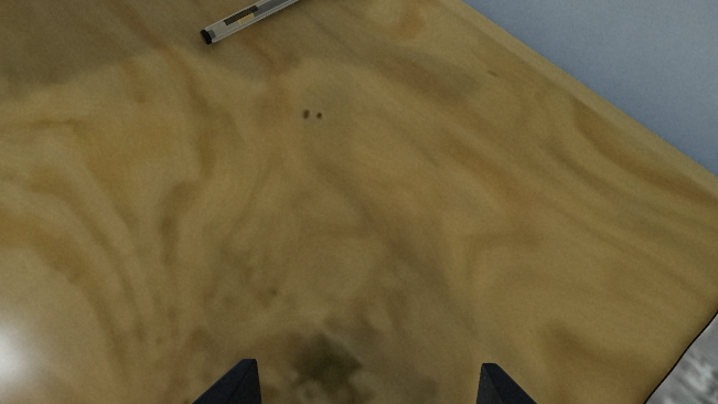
**distance from camera to the surface at (95, 192)?**
256 mm.

**Given the surface at (548, 17) and the surface at (210, 262), return the one closer to the camera.**
The surface at (210, 262).

**Next: depth of the surface at (528, 93) minus depth of the surface at (92, 347).**
69 mm.

**In the actual world, the surface at (95, 192) is how far from the surface at (210, 262)?**
74 mm.

**Need depth of the surface at (697, 220) from the camera.**
240 mm.

**Compute the depth of the surface at (464, 274) in camera coordinates.**
228 mm.

